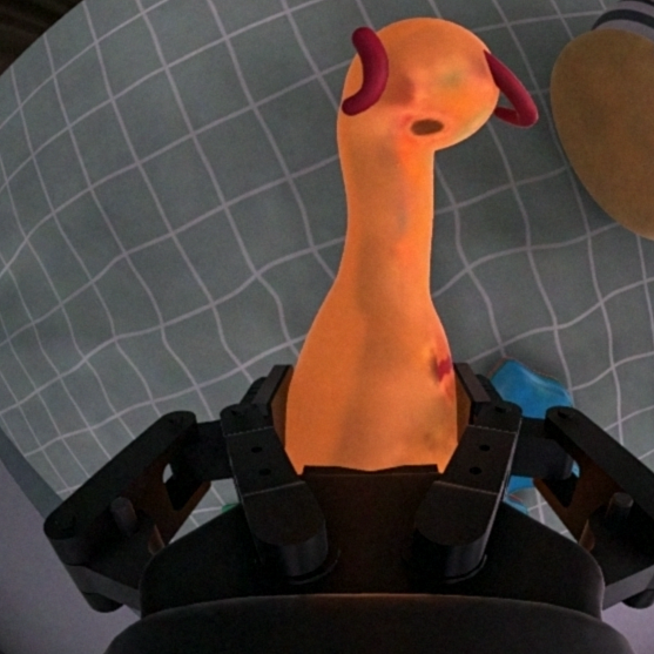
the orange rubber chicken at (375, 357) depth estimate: 11.9 cm.
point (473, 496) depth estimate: 6.1 cm.
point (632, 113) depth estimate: 11.0 cm.
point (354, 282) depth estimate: 12.5 cm.
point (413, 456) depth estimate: 11.8 cm.
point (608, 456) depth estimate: 7.5 cm.
